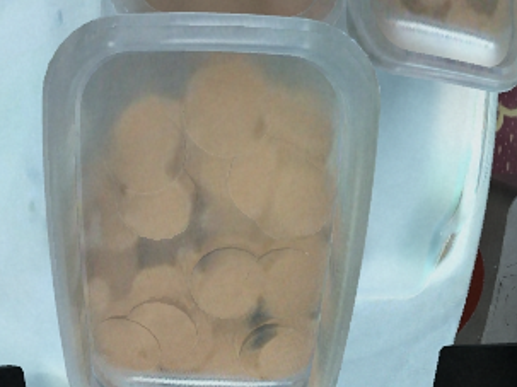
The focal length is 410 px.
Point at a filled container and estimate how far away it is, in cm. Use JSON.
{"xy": [232, 152], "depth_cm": 9.1}
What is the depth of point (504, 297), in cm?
69.3
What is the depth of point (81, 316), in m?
0.102
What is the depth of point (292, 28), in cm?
8.2
